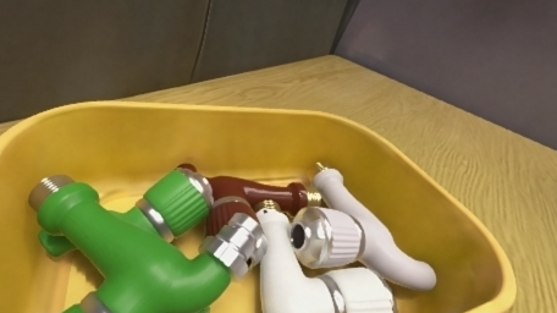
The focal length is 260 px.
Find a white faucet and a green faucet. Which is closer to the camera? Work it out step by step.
White faucet: at (336, 300), depth ≈ 12.8 cm
Green faucet: at (136, 283), depth ≈ 9.8 cm
Depths: 9.8 < 12.8
Closer to the camera: green faucet
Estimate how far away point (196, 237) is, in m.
0.171
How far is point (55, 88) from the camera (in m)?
0.235
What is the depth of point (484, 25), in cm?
52.0
